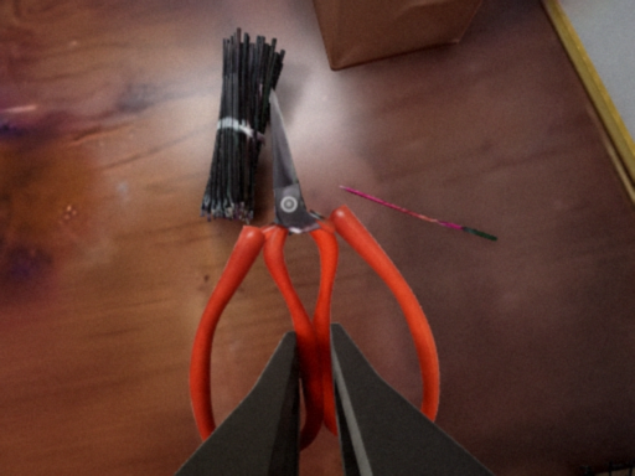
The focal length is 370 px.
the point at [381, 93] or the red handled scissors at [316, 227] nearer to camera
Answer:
The red handled scissors at [316, 227].
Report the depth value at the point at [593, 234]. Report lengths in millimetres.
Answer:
200 millimetres.
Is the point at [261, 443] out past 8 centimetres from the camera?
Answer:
No.
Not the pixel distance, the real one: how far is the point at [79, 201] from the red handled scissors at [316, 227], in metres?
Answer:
0.162 metres.
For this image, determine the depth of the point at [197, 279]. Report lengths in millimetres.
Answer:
199 millimetres.
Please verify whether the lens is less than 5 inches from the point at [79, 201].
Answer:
No.
